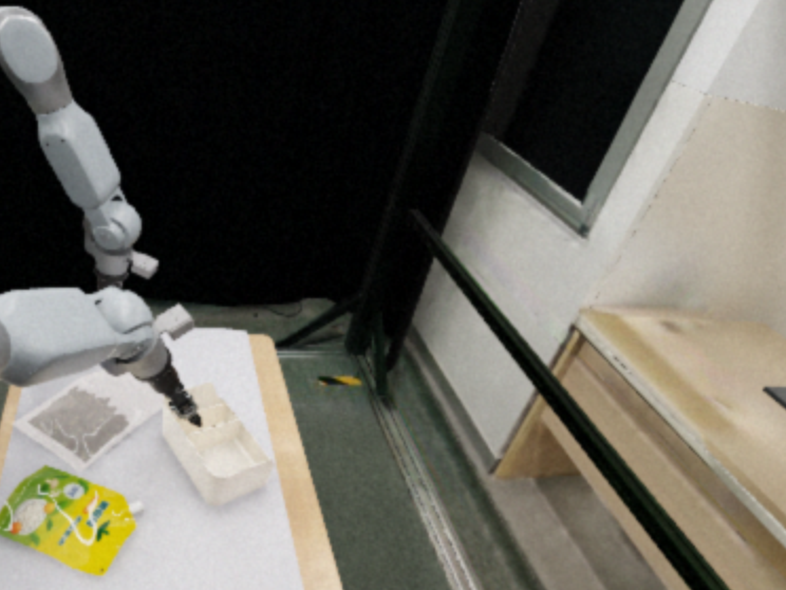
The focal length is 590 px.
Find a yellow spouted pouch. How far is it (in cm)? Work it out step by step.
Position in the image: (58, 510)
Endpoints: (11, 492), (124, 543)
Span in pixels = √((124 - 11)² + (543 - 492)²) = 124 px
Physical span ≈ 20.2 cm
Distance = focal length · physical span / span in pixels = 590 · 20.2 / 124 = 96.1 cm
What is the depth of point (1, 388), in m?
1.999
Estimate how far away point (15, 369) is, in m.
0.621
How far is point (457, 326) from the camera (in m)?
2.370
